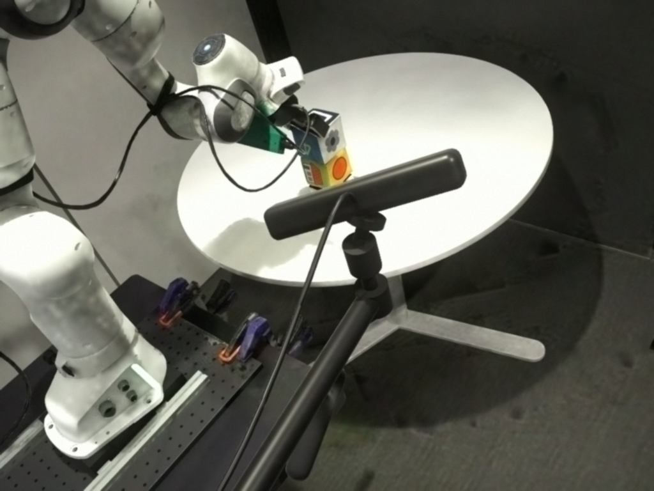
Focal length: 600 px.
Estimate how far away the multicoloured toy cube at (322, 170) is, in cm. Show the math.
True size ≈ 10.6 cm
Edges: (304, 174), (350, 164)
Size in pixels = √((350 − 304)² + (174 − 164)²) = 47 px
Distance = focal length × true size / size in pixels = 600 × 10.6 / 47 = 135.3 cm
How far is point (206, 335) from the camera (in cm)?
113.4
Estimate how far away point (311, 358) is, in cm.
203.4
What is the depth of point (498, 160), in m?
1.396
